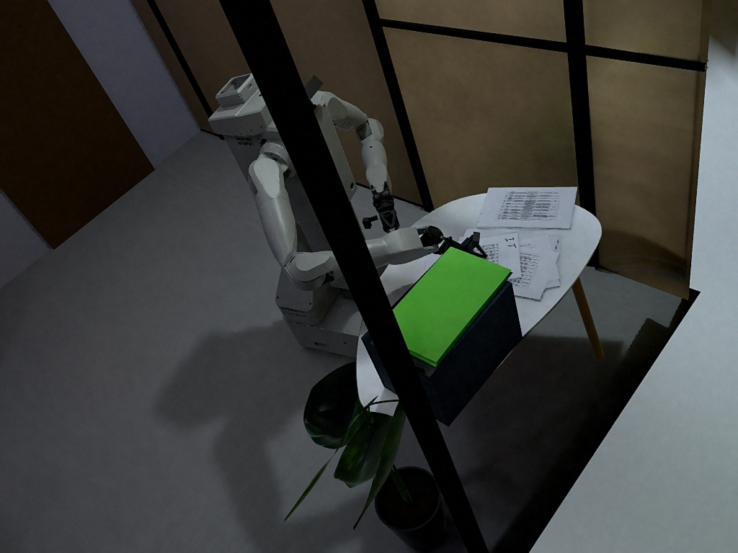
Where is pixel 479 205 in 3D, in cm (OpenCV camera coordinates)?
(42.2, -27.1, 257.0)

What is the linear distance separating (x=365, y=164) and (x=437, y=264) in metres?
0.991

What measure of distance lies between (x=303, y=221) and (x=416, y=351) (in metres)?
1.090

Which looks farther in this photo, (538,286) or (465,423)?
(465,423)

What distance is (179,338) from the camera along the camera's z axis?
3620 mm

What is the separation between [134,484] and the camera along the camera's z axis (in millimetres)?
3046

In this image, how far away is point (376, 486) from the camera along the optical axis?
1.711 metres

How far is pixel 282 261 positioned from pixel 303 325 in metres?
0.909

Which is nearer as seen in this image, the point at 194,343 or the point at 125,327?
the point at 194,343

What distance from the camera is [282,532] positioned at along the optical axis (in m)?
2.682

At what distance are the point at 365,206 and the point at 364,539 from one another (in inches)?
77.64

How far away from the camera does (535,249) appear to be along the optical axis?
2325mm

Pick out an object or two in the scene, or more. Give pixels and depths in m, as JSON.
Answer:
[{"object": "potted plant", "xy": [334, 405], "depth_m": 2.430}, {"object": "green folder", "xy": [460, 298], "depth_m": 1.914}, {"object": "printed sheet", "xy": [525, 207], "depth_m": 2.483}, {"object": "dark navy box", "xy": [488, 350], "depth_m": 1.966}]

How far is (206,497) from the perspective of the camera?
2.891m

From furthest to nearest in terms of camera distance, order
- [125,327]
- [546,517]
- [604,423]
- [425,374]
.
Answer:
1. [125,327]
2. [604,423]
3. [546,517]
4. [425,374]

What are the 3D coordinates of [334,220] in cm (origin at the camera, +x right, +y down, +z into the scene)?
(-6.4, -10.4, 125.7)

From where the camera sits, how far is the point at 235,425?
3.114m

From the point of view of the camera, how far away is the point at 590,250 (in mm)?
2263
